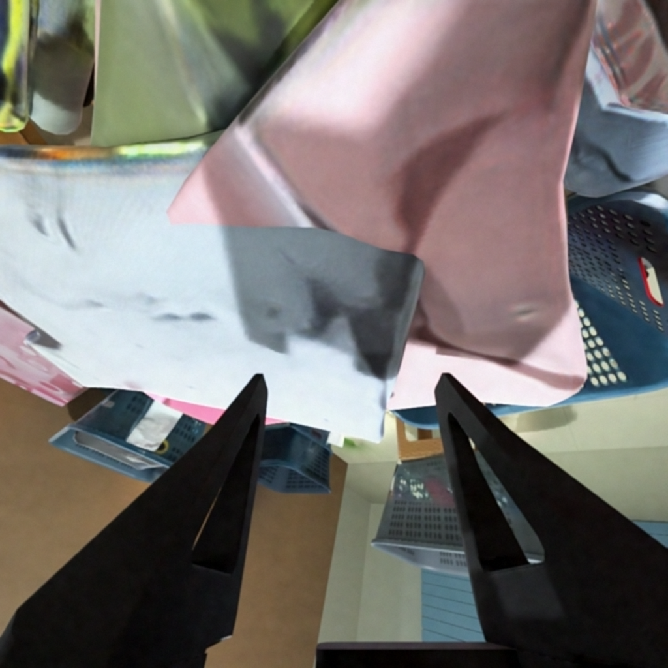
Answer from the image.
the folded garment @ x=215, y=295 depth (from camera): 11.4 cm
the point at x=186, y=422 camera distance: 103.0 cm
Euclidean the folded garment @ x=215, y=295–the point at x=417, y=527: 109.7 cm
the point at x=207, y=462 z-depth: 6.8 cm
